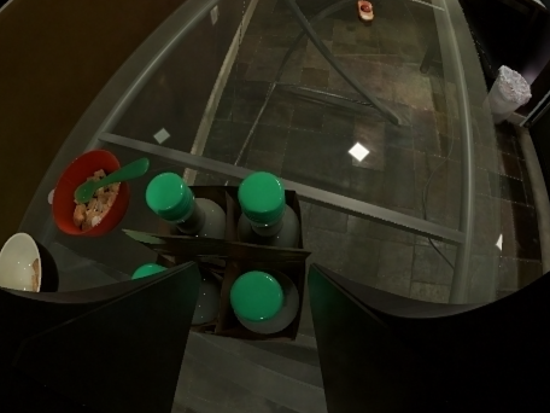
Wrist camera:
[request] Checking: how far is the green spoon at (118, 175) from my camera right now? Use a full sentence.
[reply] The camera depth at the green spoon at (118, 175) is 0.295 m.
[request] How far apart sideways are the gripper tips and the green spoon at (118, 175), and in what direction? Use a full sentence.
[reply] The off-center distance of the green spoon at (118, 175) from the gripper centerline is 0.173 m to the left.
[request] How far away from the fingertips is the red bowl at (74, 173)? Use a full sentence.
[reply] Right now, the red bowl at (74, 173) is 0.348 m from the gripper tips.
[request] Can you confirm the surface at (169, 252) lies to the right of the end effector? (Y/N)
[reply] N
